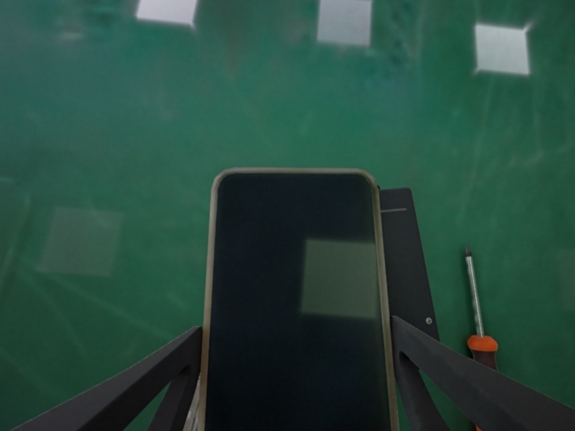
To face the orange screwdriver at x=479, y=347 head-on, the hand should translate 0.14 m to the right and 0.07 m down.
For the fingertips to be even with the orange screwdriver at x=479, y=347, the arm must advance 0.04 m.
